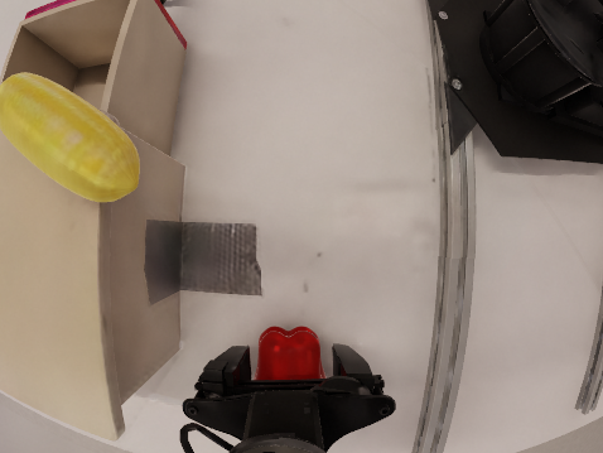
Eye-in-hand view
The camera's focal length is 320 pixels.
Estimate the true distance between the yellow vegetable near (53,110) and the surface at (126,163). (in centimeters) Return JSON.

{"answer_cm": 3.6}

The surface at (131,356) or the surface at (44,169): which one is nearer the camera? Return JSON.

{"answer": "surface at (44,169)"}

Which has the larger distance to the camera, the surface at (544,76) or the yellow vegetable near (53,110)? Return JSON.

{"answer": "surface at (544,76)"}

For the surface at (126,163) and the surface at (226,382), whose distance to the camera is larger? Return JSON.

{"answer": "surface at (226,382)"}

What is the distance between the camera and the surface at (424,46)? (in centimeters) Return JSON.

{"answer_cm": 21.8}

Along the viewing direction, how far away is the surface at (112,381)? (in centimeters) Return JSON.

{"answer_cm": 11.4}

